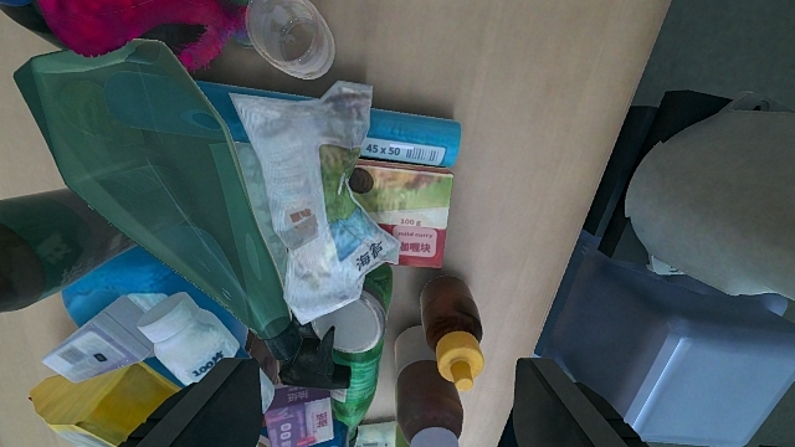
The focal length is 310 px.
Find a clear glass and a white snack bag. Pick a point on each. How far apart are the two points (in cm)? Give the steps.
Clear glass: pixel (280, 26), depth ≈ 26.0 cm
White snack bag: pixel (334, 134), depth ≈ 25.1 cm
Difference across the image ≈ 10.4 cm
Depth difference = 26.0 − 25.1 = 0.9 cm
Straight-line distance = √(difference across the image² + depth difference²) = √(10.4² + 0.9²) = 10.4 cm
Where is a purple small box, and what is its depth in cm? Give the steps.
Position in the image: (286, 416)
Edge pixels: (264, 415), (332, 415)
Apparent size = 332 − 264 = 68 px
Physical size ≈ 6.5 cm
Distance = focal length × physical size / apparent size = 310 × 6.5 / 68 = 29.6 cm
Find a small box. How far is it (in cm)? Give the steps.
Position in the image: (99, 340)
Edge pixels: (83, 325), (117, 368)
Apparent size = √((117 − 83)² + (368 − 325)²) = 55 px
Physical size ≈ 4.5 cm
Distance = focal length × physical size / apparent size = 310 × 4.5 / 55 = 25.4 cm
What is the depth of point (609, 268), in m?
0.493
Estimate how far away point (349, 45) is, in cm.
28.1
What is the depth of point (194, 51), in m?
0.225
